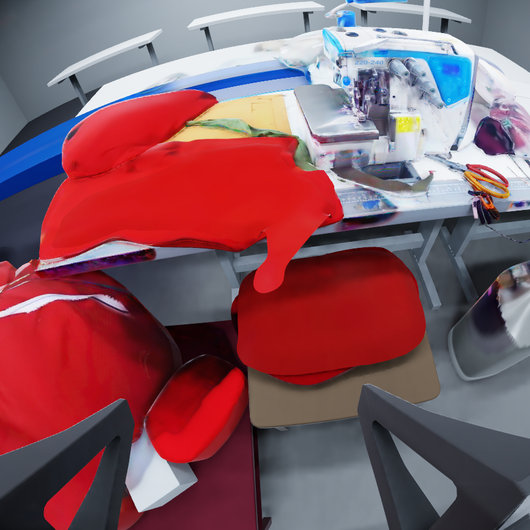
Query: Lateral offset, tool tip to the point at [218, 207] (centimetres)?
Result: Left: 3.8 centimetres
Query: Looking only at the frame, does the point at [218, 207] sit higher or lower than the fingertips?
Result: Higher
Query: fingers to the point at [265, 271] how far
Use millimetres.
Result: 303 millimetres
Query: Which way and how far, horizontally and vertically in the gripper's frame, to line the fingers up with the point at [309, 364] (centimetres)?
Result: Right: 11.9 centimetres, down: 24.0 centimetres
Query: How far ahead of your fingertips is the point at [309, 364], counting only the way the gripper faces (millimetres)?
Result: 357 millimetres
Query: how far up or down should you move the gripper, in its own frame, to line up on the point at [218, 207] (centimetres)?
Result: Up: 3.4 centimetres
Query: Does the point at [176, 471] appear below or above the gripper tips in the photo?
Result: Below
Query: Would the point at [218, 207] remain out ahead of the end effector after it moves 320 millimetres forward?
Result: Yes
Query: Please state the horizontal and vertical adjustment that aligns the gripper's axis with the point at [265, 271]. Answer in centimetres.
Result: Right: 3.2 centimetres, down: 4.2 centimetres
